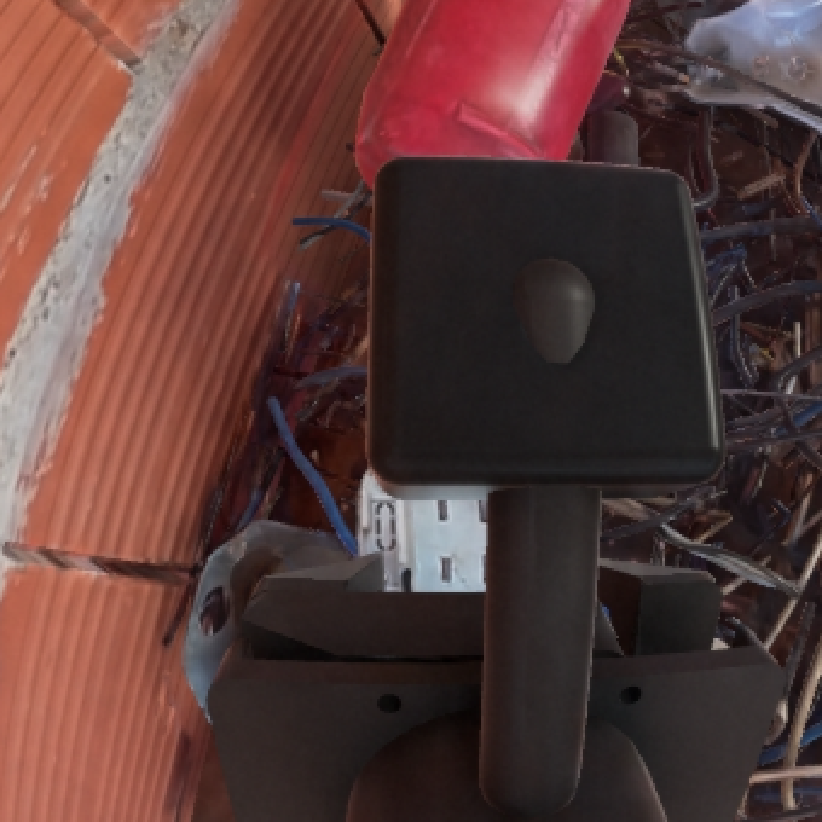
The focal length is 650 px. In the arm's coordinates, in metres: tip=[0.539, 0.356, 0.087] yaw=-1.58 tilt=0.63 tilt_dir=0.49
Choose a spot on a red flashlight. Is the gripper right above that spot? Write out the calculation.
Red flashlight: pixel (523, 47)
Spot straight below the gripper: (475, 572)
Offset right in the image ~ 0.037 m
Offset up in the image ~ 0.164 m
Image right, in the arm's axes = (cos(yaw), sin(yaw)) = (cos(-1.58), sin(-1.58)) = (-0.009, -1.000)
Image up, in the arm's axes = (-sin(yaw), cos(yaw)) = (1.000, -0.009)
Move = offset right * image right + offset up * image up = 0.037 * (-0.009, -1.000) + 0.164 * (1.000, -0.009) = (0.164, -0.038) m
Goal = tip + move = (0.539, 0.356) + (0.164, -0.038) = (0.703, 0.318) m
Length of the move = sqrt(0.164**2 + (-0.038)**2) = 0.168 m
Lined up (within 0.02 m)? 0.168 >= 0.02, so no
